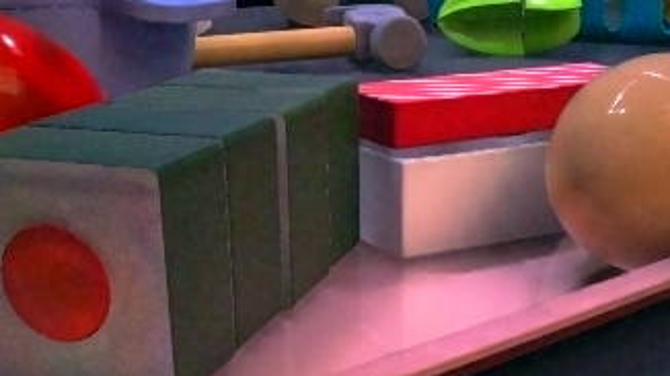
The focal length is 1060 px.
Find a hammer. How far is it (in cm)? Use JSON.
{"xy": [403, 33], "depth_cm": 50.1}
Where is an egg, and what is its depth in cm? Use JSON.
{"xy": [638, 181], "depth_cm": 19.6}
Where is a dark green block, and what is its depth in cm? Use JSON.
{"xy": [35, 247], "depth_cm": 15.5}
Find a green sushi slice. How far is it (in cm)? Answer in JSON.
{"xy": [251, 165], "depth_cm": 17.6}
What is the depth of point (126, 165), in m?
0.146
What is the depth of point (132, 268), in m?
0.151
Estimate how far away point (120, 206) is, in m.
0.148
